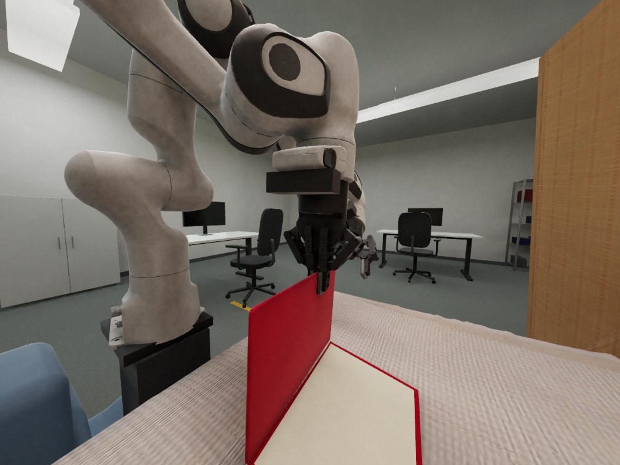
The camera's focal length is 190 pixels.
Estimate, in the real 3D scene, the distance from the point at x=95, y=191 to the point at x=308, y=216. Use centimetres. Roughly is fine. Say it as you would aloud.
Thirty-six centimetres.
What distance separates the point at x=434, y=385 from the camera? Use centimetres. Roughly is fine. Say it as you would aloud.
Thirty-two centimetres.
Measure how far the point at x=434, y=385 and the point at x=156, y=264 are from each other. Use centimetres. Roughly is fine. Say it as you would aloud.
Fifty-seven centimetres.
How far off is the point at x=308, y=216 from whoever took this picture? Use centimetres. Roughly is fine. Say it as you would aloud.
Twenty-nine centimetres.
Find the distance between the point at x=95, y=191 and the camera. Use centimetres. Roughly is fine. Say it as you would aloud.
Thirty-one centimetres.
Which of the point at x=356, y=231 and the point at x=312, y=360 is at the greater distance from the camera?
The point at x=356, y=231.
